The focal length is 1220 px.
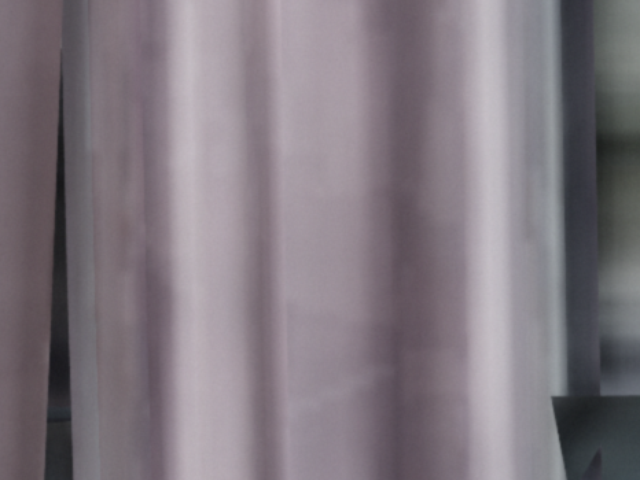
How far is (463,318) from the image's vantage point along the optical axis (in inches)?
3.22

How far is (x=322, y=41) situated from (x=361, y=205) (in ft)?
0.037

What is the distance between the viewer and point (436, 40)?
83mm

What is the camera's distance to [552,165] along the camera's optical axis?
3.49 inches

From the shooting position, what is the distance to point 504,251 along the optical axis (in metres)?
0.084

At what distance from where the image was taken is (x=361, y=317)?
0.267 feet

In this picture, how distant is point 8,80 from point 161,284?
17 mm

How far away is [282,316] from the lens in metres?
0.081

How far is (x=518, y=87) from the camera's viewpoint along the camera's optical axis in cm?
8.6

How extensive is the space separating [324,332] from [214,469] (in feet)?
0.038

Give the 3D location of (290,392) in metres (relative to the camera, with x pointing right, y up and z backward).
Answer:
(-0.002, -0.010, -0.080)

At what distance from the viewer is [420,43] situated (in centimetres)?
8.3

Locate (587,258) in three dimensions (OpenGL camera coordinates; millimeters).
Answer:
(19, -1, -89)

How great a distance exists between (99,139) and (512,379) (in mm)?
33

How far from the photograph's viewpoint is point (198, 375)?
0.080 m

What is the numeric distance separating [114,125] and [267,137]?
10 millimetres

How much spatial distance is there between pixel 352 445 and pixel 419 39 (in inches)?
1.09

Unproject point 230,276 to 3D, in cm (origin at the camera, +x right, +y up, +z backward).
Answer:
(-0.6, -0.2, -8.2)
